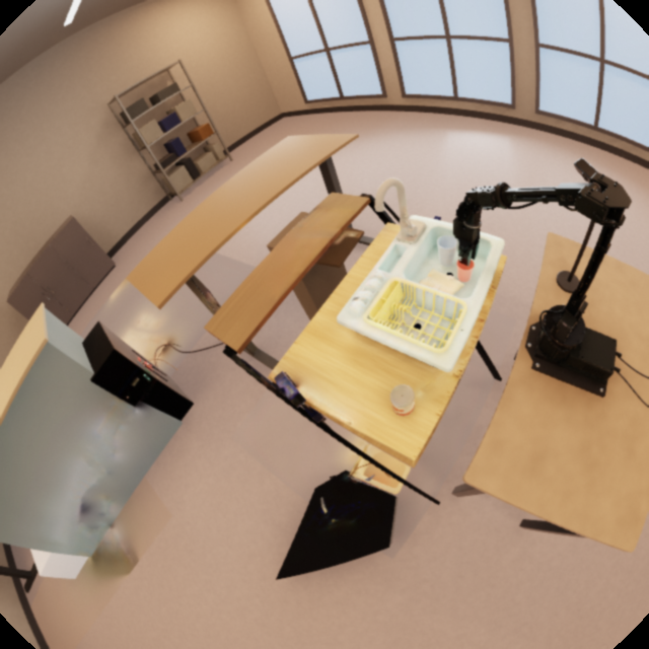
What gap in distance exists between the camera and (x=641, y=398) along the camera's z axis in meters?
0.396

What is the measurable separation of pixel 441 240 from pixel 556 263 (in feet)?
1.218

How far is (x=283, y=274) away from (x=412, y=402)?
45.9cm

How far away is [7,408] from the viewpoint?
0.702 metres

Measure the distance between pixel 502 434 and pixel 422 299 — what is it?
338 mm

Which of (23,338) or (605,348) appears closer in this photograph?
(605,348)

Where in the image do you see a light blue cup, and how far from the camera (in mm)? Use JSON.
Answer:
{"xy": [445, 259], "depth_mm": 678}

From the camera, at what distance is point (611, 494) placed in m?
0.330

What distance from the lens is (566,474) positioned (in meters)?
0.400

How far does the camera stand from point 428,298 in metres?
0.624

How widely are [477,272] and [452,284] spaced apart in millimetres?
89

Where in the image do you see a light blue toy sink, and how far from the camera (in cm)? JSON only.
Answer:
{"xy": [419, 238], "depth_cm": 70.2}

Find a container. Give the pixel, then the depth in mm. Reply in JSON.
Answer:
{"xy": [403, 398], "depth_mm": 524}

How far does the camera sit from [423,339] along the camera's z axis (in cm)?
54.5

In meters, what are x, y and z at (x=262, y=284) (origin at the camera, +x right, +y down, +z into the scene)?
(-0.165, -0.106, 0.774)

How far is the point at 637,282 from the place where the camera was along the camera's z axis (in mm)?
532

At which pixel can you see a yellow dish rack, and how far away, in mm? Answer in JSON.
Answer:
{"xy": [376, 308], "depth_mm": 625}

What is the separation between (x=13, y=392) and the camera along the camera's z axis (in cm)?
72.4

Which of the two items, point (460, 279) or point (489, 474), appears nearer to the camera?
point (489, 474)

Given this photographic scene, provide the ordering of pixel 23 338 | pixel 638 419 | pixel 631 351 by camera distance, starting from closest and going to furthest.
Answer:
pixel 638 419, pixel 631 351, pixel 23 338

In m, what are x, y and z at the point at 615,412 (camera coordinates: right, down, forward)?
(0.636, 0.192, 0.414)
